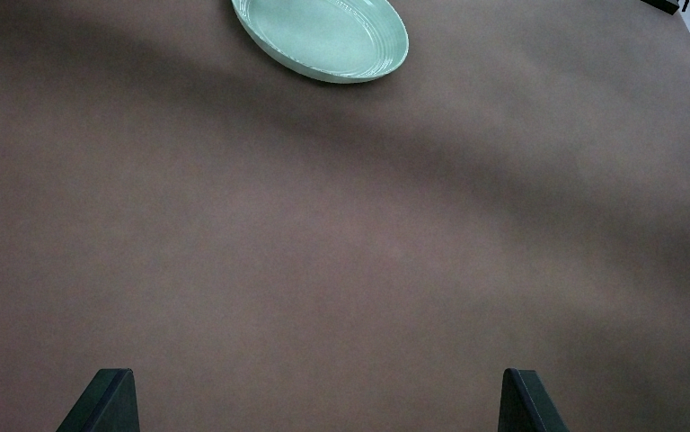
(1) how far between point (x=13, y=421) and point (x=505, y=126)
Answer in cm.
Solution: 55.4 cm
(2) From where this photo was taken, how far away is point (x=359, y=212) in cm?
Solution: 53.3 cm
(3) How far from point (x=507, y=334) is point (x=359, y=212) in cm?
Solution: 16.0 cm
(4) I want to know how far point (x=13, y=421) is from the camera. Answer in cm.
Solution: 34.0 cm
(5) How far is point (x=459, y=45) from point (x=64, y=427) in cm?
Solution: 72.4 cm
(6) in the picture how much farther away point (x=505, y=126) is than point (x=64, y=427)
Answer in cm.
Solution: 58.3 cm
